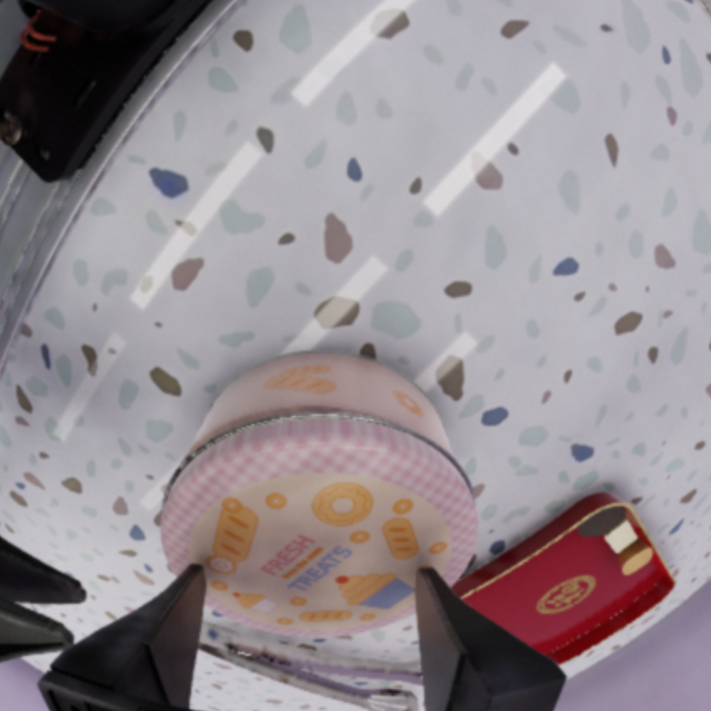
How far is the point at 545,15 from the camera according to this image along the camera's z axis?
0.137 m

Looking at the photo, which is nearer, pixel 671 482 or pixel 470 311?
pixel 470 311

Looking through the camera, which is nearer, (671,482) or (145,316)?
(145,316)

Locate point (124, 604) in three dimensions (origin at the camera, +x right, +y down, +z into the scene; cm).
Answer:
(-20.2, 23.4, 29.9)

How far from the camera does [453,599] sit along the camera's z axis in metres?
0.130

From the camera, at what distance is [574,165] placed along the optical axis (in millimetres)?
167

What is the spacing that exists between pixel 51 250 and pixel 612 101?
0.297m

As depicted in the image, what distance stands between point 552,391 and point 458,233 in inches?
4.07

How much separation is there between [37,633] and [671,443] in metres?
0.372

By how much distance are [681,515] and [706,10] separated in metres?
0.387

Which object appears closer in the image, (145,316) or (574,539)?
(145,316)

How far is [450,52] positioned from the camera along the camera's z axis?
0.147m

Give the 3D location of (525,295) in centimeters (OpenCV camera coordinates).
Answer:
(8.3, -2.7, 19.3)

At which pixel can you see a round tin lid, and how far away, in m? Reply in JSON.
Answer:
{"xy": [277, 552], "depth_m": 0.152}

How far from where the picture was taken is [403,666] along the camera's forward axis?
31.2 centimetres

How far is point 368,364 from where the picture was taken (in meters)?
0.195

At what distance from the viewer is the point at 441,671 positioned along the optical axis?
11.1 cm

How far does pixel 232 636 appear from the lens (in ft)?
0.965
